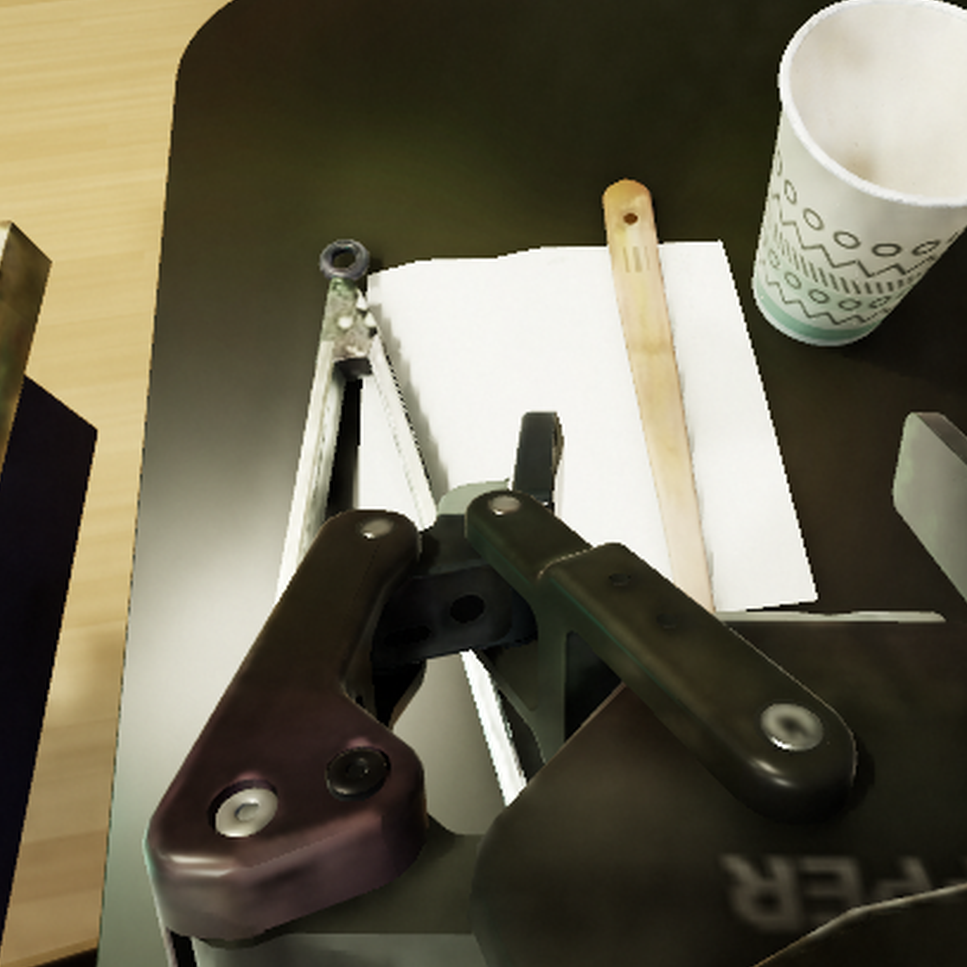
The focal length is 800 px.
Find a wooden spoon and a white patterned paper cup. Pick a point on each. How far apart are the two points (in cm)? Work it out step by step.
Wooden spoon: at (636, 202), depth ≈ 37.3 cm
White patterned paper cup: at (861, 124), depth ≈ 32.0 cm
Offset in the image plane ≈ 8.8 cm
Depth offset = 37.3 − 32.0 = 5.3 cm
Total distance = √(offset in the image plane² + depth offset²) = √(8.8² + 5.3²) = 10.3 cm
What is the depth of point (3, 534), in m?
0.30
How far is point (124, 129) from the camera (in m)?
1.36
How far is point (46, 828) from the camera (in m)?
0.88
